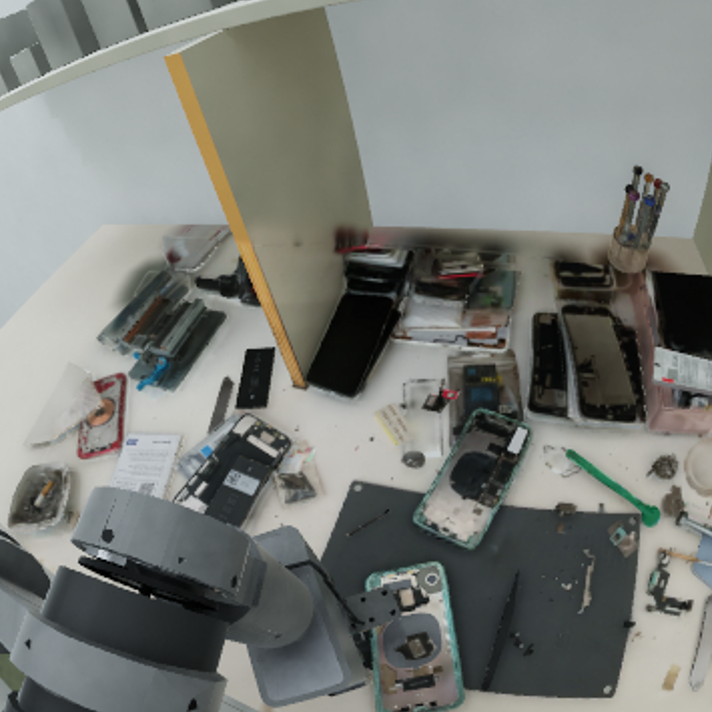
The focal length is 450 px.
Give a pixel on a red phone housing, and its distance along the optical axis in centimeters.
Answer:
(97, 424), 56.8 centimeters

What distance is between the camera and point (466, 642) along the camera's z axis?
1.155 ft

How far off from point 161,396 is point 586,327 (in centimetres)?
57.9

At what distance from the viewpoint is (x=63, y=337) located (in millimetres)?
710

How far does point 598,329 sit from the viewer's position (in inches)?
20.26

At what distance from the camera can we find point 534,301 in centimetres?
60.1

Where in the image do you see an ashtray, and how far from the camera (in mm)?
(33,482), 494 mm

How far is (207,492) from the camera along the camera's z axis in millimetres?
481

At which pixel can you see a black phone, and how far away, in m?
(358, 323), 0.607 m

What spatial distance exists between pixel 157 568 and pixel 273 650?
0.144 metres

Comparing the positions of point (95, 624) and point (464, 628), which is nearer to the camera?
point (95, 624)

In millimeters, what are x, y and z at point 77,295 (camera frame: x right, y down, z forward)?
(-578, -105, 793)

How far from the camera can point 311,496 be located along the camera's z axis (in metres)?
0.473

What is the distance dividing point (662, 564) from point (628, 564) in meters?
0.040

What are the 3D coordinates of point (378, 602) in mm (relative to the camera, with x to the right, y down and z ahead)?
(22, 171, 279)

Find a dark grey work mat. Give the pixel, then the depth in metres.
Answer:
(526, 542), 0.404 metres

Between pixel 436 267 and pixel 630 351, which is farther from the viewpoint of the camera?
pixel 436 267

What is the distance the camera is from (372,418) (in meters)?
0.532

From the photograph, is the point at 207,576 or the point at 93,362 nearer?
the point at 207,576

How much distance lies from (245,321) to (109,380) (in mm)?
238

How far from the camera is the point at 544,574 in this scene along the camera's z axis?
14.92 inches
